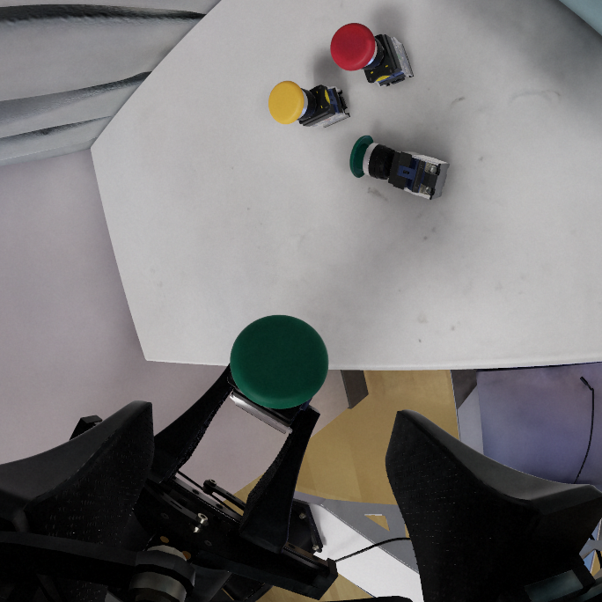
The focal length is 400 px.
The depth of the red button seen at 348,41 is 0.242 metres.
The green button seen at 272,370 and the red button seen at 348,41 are 0.238 metres apart.
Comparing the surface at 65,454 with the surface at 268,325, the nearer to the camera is the surface at 65,454.
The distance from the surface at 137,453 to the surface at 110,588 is 0.069 metres.
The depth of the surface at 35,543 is 0.037 metres.
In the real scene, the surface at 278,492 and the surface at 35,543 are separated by 0.151 metres, point to point.
